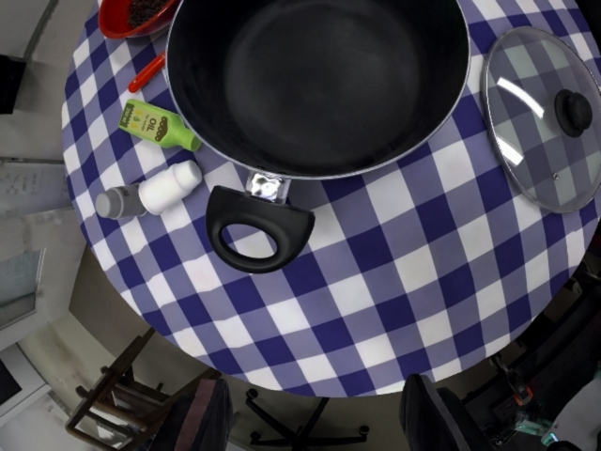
[request] Guess how far the white shaker located at (180, 177) is from the lens. Report lengths in millimetres. Number only.
[reply] 272
[request] Guess how far the red bowl located at (108, 23) is from the lens. Report lengths in millimetres. Number only.
[reply] 243
[request] Guess how far the glass lid located at (557, 163) is from the lens. Report lengths in millimetres. Number only.
[reply] 213
[request] Guess how far the black pot located at (407, 68) is from the lens. Report lengths in millimetres. Number only.
[reply] 248
[request] Guess how far the green oil bottle located at (167, 135) is from the lens. Report lengths in millimetres. Number only.
[reply] 275
[request] Guess how far the wooden chair located at (144, 412) is from the lens. Report lengths in millimetres. Number only.
[reply] 916
[request] Based on this photo, what's the distance between the glass lid located at (557, 163) and the office chair located at (292, 441)? Report lengths in millimetres. Number only.
[reply] 1486
[request] Range to the office chair located at (292, 441)? Report lengths in millimetres. Number only.
[reply] 1084
